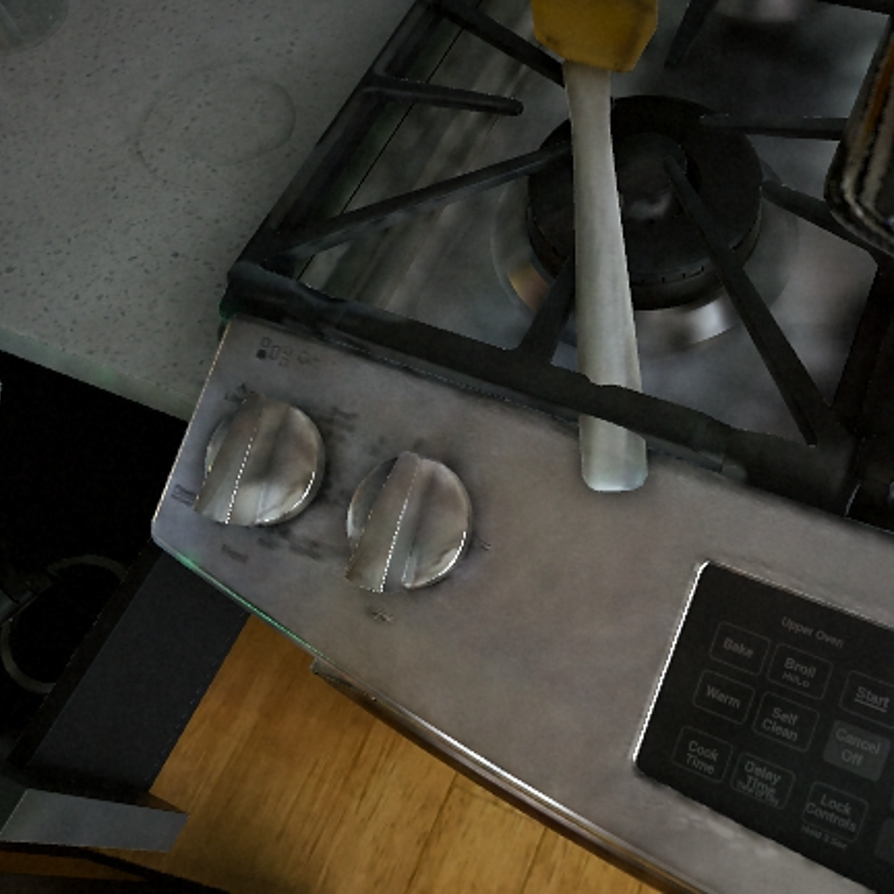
In camera coordinates, the yellow spatula near [615, 32] has a depth of 16 inches.
The range knob near [410, 543] is approximately 2 inches in width.
The depth of the range knob near [410, 543] is 13 inches.
The yellow spatula near [615, 32] and the range knob near [410, 543] are 10 inches apart.
